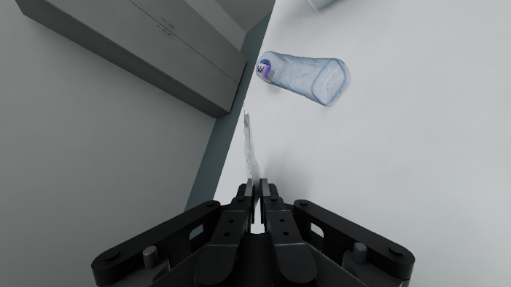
What's the depth of the clear plastic bottle in this frame in cm?
Answer: 23.6
The clear plastic bottle — how much sideways and how much up or down to line up in cm?
Answer: right by 7.8, up by 11.7
